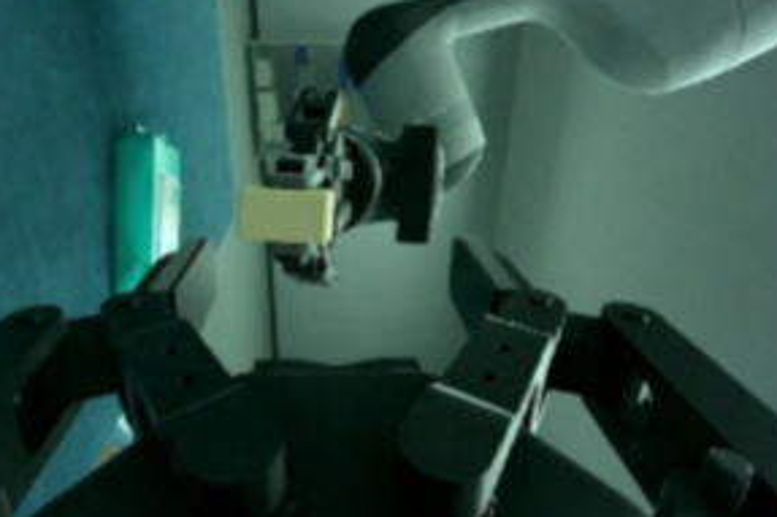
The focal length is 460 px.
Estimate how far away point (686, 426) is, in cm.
7.6
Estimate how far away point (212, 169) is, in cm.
85.6
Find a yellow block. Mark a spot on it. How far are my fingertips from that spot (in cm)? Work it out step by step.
Where the fingertips would meet: at (333, 261), depth ≈ 15.3 cm
Yellow block: at (293, 212), depth ≈ 20.8 cm
Ahead = object depth − fingertip depth = 20.8 − 15.3 = 5.5 cm
Right of the fingertips ≈ -1.8 cm
Down from the fingertips ≈ -1.7 cm
Distance = √(ahead² + right² + down²) = √(5.5² + (-1.8)² + (-1.7)²) = 6.0 cm
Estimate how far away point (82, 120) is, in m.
0.420
